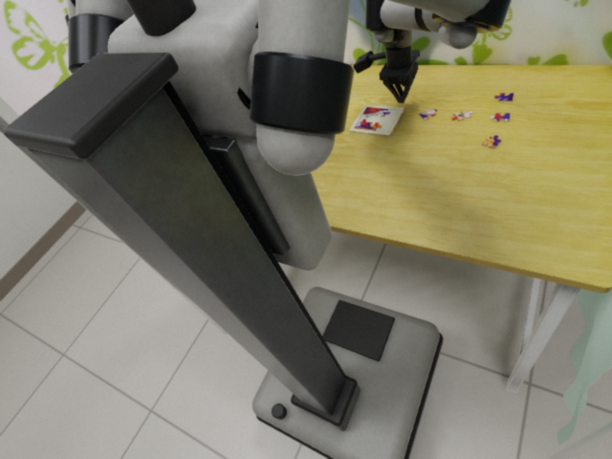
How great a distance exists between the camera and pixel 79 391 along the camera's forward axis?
5.164ft

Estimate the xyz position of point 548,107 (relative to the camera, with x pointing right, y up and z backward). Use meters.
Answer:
(0.543, 0.273, -0.835)

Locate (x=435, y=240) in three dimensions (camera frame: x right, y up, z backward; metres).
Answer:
(0.245, -0.021, -0.705)

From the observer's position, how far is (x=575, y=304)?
126.6cm

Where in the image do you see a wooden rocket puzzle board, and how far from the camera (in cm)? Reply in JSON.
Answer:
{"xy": [390, 121], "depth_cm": 94.5}

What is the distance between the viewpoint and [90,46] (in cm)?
44.8

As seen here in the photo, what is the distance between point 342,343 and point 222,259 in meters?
0.82

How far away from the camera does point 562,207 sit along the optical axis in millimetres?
677

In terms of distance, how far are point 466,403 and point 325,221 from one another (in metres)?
0.92

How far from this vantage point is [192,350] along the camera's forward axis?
5.085 feet

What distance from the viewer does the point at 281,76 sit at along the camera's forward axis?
0.32 metres

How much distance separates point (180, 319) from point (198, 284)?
4.293 feet

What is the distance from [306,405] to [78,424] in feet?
3.46

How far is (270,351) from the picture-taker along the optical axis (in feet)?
2.06

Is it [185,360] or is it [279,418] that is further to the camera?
[185,360]

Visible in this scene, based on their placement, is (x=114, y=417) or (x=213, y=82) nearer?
(x=213, y=82)

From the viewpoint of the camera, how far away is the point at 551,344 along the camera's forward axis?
3.976ft

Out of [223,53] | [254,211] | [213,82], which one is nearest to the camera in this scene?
[223,53]
